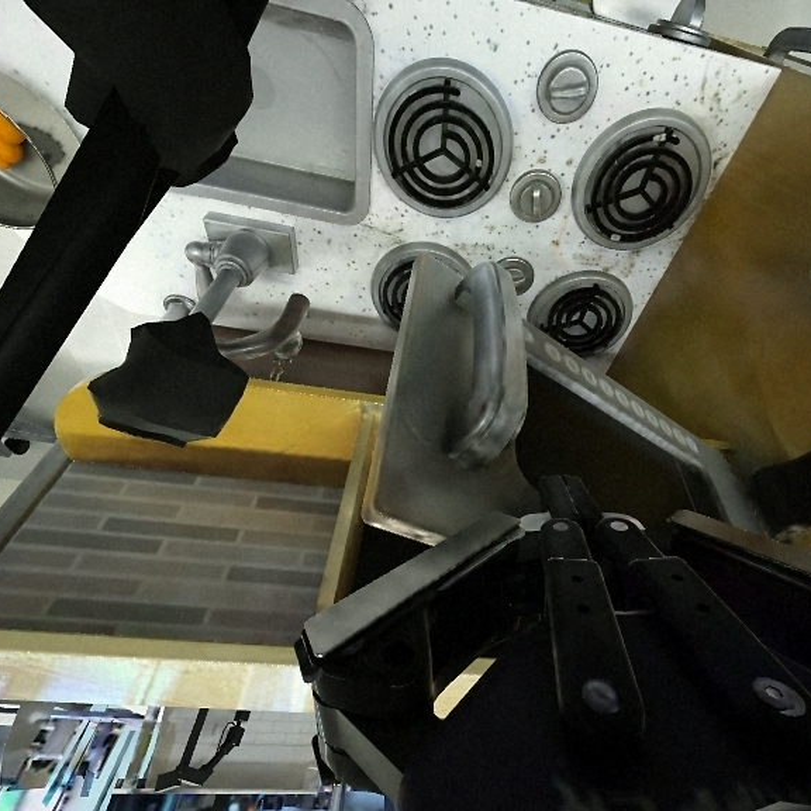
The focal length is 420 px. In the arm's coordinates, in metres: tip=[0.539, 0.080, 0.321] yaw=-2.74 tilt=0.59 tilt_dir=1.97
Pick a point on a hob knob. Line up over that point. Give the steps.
Hob knob: at (570, 95)
Where the gripper would land: (509, 166)
Error right in the image ≈ 0.049 m
Error up in the image ≈ 0.059 m
Image right, in the arm's axes = (cos(yaw), sin(yaw)) = (cos(-2.74), sin(-2.74)) = (-0.920, -0.391)
Image up, in the arm's axes = (-sin(yaw), cos(yaw)) = (0.391, -0.920)
Move = error right · image right + error up · image up = 0.049 · (-0.920, -0.391) + 0.059 · (0.391, -0.920) = (-0.022, -0.073) m
Goal = tip + move = (0.539, 0.080) + (-0.022, -0.073) = (0.517, 0.007) m
Length of the move = √((-0.022)² + (-0.073)²) = 0.076 m
Already lined up (within 0.02 m)? 0.076 ≥ 0.02, so no
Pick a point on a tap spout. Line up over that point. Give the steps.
Tap spout: at (261, 342)
Where the gripper would land: (509, 166)
Error right in the image ≈ -0.216 m
Error up in the image ≈ -0.077 m
Image right, in the arm's axes = (cos(yaw), sin(yaw)) = (cos(-2.74), sin(-2.74)) = (-0.920, -0.391)
Image up, in the arm's axes = (-sin(yaw), cos(yaw)) = (0.391, -0.920)
Move = error right · image right + error up · image up = -0.216 · (-0.920, -0.391) + (-0.077) · (0.391, -0.920) = (0.169, 0.155) m
Goal = tip + move = (0.539, 0.080) + (0.169, 0.155) = (0.708, 0.235) m
Length of the move = √(0.169² + 0.155²) = 0.229 m
Already lined up (within 0.02 m)? 0.229 ≥ 0.02, so no
